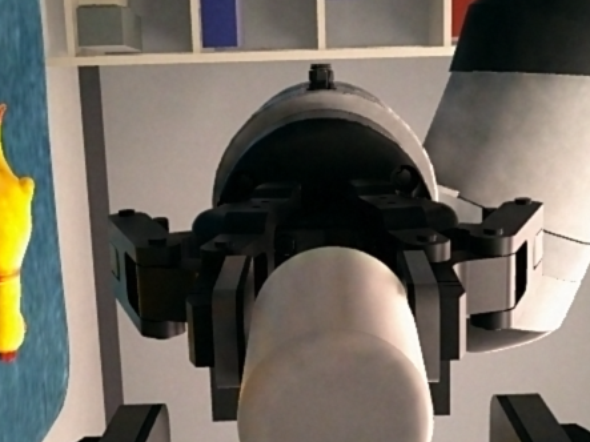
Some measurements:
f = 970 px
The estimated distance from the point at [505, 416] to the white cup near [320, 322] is 4.0 cm.
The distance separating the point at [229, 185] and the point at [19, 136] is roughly 37.0 cm.
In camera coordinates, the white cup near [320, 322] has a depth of 16.5 cm.
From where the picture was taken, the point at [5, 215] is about 54.9 cm away.
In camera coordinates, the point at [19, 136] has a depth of 65.7 cm.
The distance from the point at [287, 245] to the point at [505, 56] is 19.2 cm.
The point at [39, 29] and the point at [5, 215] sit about 21.3 cm from each other.
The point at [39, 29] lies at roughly 71.2 cm from the camera.
